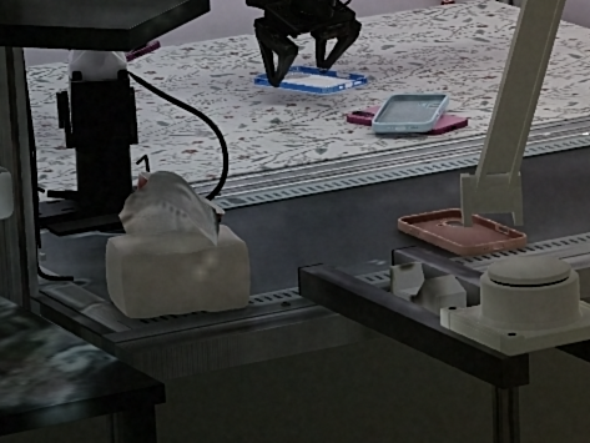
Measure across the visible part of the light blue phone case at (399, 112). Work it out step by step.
Physical span ≈ 8.1 cm
Edges: (376, 112), (442, 112)
Span in pixels = 442 − 376 = 66 px
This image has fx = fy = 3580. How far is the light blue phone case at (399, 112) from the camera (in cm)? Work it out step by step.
Depth = focal length × physical span / span in pixels = 3580 × 8.1 / 66 = 439.4 cm
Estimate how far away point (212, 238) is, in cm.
361.2
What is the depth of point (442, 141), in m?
4.308
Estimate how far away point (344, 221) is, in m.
3.962
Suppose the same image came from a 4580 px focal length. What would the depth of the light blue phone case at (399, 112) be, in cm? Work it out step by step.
Depth = focal length × physical span / span in pixels = 4580 × 8.1 / 66 = 562.1 cm
